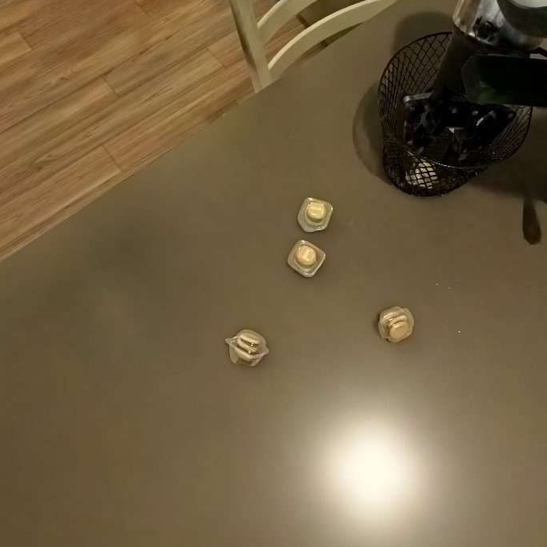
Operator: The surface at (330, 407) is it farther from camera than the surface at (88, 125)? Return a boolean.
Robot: false
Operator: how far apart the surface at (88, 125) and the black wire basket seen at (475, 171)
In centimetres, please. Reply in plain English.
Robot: Around 165.5 centimetres, point to point.
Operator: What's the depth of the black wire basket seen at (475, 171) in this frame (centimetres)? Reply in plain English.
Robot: Approximately 49.3 centimetres.
